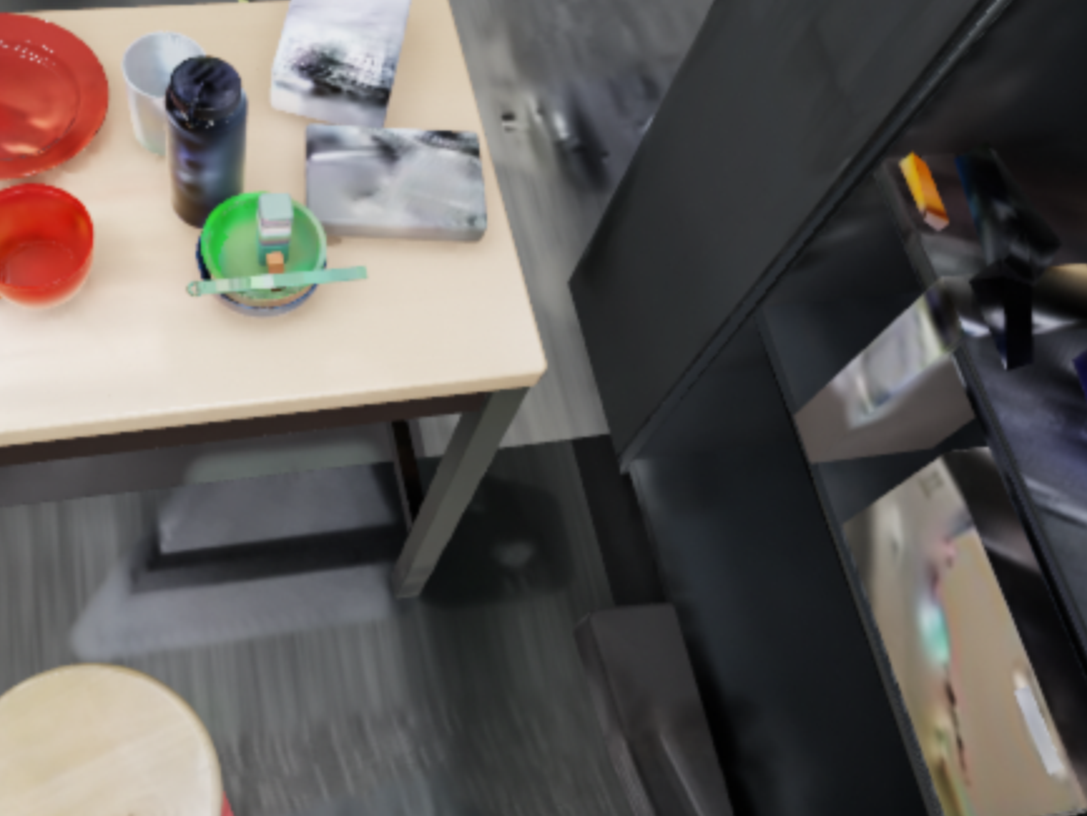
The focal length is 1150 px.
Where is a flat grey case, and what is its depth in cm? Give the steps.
Pixel: (387, 182)
Opposite edges: (304, 179), (484, 187)
Size in pixels = sqrt((484 - 304)^2 + (187 - 179)^2) = 180 px
Real size ≈ 22.1 cm
Distance from the camera = focal length * real size / size in pixels = 1150 * 22.1 / 180 = 141.2 cm
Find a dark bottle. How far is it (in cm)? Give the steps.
Pixel: (207, 151)
Opposite edges: (166, 155), (246, 155)
Size in pixels = 246 - 166 = 80 px
Real size ≈ 8.8 cm
Distance from the camera = focal length * real size / size in pixels = 1150 * 8.8 / 80 = 126.5 cm
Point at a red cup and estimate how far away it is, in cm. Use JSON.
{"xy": [31, 232], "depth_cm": 134.2}
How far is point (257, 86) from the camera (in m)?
1.488
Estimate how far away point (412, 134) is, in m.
1.443
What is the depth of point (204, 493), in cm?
229.5
